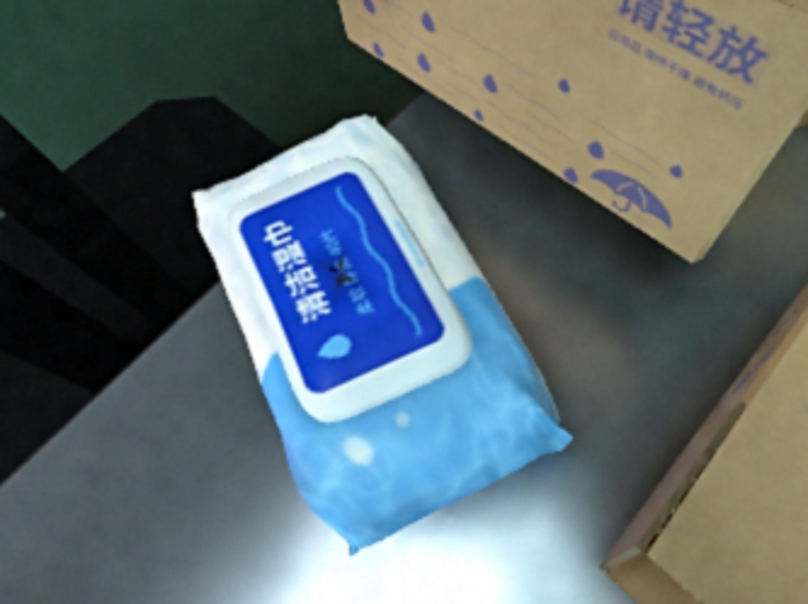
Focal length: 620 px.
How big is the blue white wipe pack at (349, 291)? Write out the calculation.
Real span ≈ 15.0 cm
Edge pixels: (281, 155), (454, 501)
Span in the image = sqrt((454 - 281)^2 + (501 - 155)^2) = 387 px
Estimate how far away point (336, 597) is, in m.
0.221
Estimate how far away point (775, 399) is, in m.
0.159
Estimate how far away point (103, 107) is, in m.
1.239
